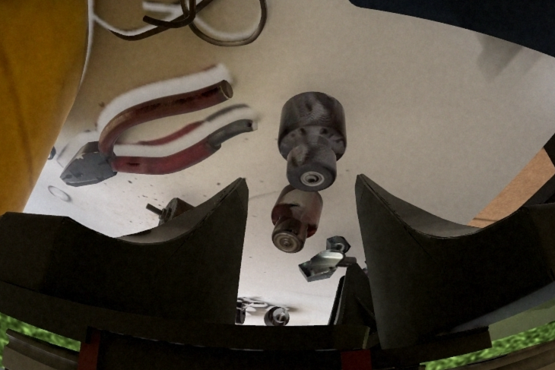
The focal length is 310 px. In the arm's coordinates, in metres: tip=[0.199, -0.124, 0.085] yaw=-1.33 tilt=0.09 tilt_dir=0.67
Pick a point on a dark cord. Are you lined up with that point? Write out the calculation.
Dark cord: pixel (184, 20)
Spot straight below the gripper: (300, 165)
Error right in the picture ~ -0.056 m
Error up in the picture ~ 0.058 m
Picture right, in the arm's axes = (cos(yaw), sin(yaw)) = (cos(-1.33), sin(-1.33)) = (0.238, -0.971)
Picture up, in the arm's axes = (-sin(yaw), cos(yaw)) = (0.971, 0.238)
Move = error right * picture right + error up * picture up = -0.056 * (0.238, -0.971) + 0.058 * (0.971, 0.238) = (0.043, 0.068) m
Goal = tip + move = (0.199, -0.124) + (0.043, 0.068) = (0.242, -0.056) m
Distance to move = sqrt(0.043**2 + 0.068**2) = 0.080 m
Lined up (within 0.02 m)? 0.080 >= 0.02, so no
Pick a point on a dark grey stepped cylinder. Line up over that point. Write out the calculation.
Dark grey stepped cylinder: pixel (315, 117)
Spot straight below the gripper: (300, 165)
Error right in the picture ~ 0.007 m
Error up in the picture ~ 0.010 m
Picture right, in the arm's axes = (cos(yaw), sin(yaw)) = (cos(-1.33), sin(-1.33)) = (0.238, -0.971)
Picture up, in the arm's axes = (-sin(yaw), cos(yaw)) = (0.971, 0.238)
Move = error right * picture right + error up * picture up = 0.007 * (0.238, -0.971) + 0.010 * (0.971, 0.238) = (0.011, -0.004) m
Goal = tip + move = (0.199, -0.124) + (0.011, -0.004) = (0.210, -0.128) m
Distance to move = sqrt(0.011**2 + (-0.004)**2) = 0.012 m
Lined up to begin with (within 0.02 m)? 0.012 < 0.02, so yes
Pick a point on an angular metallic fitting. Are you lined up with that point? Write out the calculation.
Angular metallic fitting: pixel (333, 256)
Spot straight below the gripper: (300, 165)
Error right in the picture ~ 0.023 m
Error up in the picture ~ -0.158 m
Picture right, in the arm's axes = (cos(yaw), sin(yaw)) = (cos(-1.33), sin(-1.33)) = (0.238, -0.971)
Picture up, in the arm's axes = (-sin(yaw), cos(yaw)) = (0.971, 0.238)
Move = error right * picture right + error up * picture up = 0.023 * (0.238, -0.971) + (-0.158) * (0.971, 0.238) = (-0.148, -0.060) m
Goal = tip + move = (0.199, -0.124) + (-0.148, -0.060) = (0.051, -0.184) m
Distance to move = sqrt((-0.148)**2 + (-0.060)**2) = 0.160 m
Lined up (within 0.02 m)? 0.160 >= 0.02, so no
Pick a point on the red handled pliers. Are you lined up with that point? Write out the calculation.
Red handled pliers: pixel (80, 168)
Spot straight below the gripper: (300, 165)
Error right in the picture ~ -0.181 m
Error up in the picture ~ -0.043 m
Picture right, in the arm's axes = (cos(yaw), sin(yaw)) = (cos(-1.33), sin(-1.33)) = (0.238, -0.971)
Picture up, in the arm's axes = (-sin(yaw), cos(yaw)) = (0.971, 0.238)
Move = error right * picture right + error up * picture up = -0.181 * (0.238, -0.971) + (-0.043) * (0.971, 0.238) = (-0.085, 0.166) m
Goal = tip + move = (0.199, -0.124) + (-0.085, 0.166) = (0.114, 0.042) m
Distance to move = sqrt((-0.085)**2 + 0.166**2) = 0.186 m
Lined up (within 0.02 m)? 0.186 >= 0.02, so no
